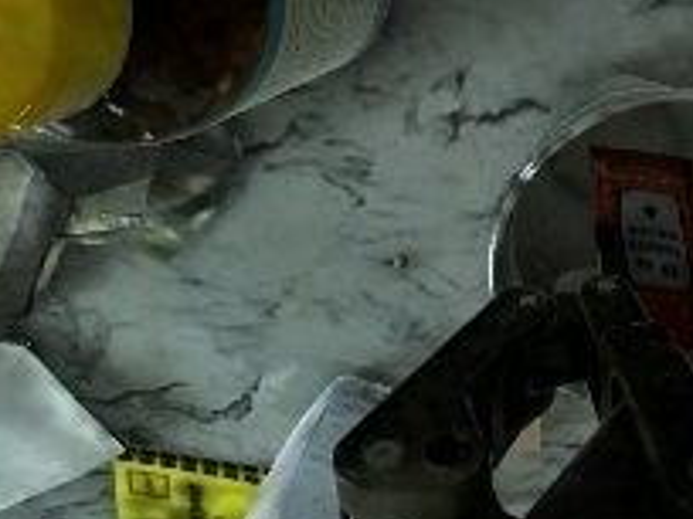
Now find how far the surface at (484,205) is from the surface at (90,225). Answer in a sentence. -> The Euclidean distance from the surface at (90,225) to the surface at (484,205) measures 7.0 in.
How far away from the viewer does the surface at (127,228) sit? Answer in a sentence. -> Seen from the camera, the surface at (127,228) lies at a depth of 10.8 in.
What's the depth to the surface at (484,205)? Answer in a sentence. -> The depth at the surface at (484,205) is 10.2 in.
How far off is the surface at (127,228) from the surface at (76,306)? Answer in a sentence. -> In the real scene, the surface at (76,306) and the surface at (127,228) are separated by 4.4 in, point to point.
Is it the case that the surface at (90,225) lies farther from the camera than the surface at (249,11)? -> yes
